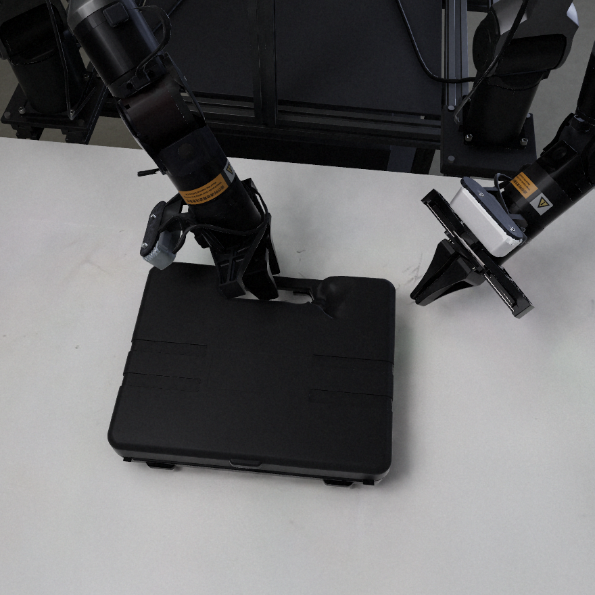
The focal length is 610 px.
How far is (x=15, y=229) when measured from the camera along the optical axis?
77.0cm

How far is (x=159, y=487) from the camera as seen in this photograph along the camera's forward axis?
60.6cm

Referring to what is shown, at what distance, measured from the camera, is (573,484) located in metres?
0.605

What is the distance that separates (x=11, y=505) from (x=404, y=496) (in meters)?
0.389

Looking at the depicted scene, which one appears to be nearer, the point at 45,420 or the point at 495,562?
the point at 495,562

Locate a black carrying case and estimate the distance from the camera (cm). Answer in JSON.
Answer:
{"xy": [324, 401], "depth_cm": 59.3}

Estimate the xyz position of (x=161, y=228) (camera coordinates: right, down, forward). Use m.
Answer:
(-0.135, -0.069, 0.607)

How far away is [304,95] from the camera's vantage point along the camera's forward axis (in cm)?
92.8

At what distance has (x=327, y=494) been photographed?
60.1cm

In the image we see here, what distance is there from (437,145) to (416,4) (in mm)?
297

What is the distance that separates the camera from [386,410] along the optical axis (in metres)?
0.587

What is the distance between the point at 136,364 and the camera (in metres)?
0.612

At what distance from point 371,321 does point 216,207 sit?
0.647ft

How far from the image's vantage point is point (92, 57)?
1.663ft

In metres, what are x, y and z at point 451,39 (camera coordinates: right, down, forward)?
(0.241, -0.402, 0.961)

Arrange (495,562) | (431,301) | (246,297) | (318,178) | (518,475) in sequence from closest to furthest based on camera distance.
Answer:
(495,562) < (518,475) < (431,301) < (246,297) < (318,178)

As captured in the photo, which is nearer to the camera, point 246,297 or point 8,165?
point 246,297

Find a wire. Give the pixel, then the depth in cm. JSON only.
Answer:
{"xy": [432, 76], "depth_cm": 93.2}

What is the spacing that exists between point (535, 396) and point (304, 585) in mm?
310
